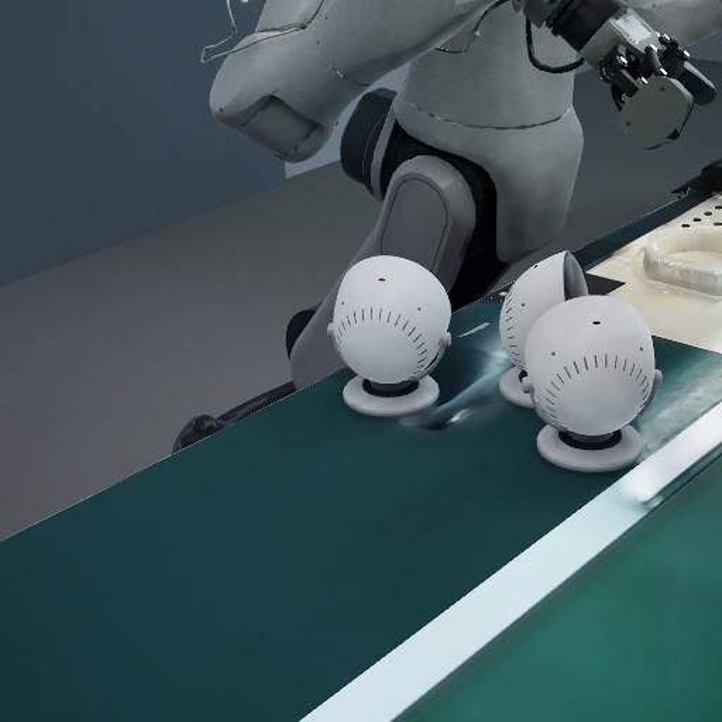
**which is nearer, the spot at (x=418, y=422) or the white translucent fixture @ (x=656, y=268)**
The spot at (x=418, y=422)

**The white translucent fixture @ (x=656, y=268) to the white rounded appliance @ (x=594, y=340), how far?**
45 centimeters

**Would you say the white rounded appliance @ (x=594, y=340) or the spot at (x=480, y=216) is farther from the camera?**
The spot at (x=480, y=216)

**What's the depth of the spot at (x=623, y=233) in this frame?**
168 centimeters

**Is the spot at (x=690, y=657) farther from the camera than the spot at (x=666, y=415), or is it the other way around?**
The spot at (x=666, y=415)

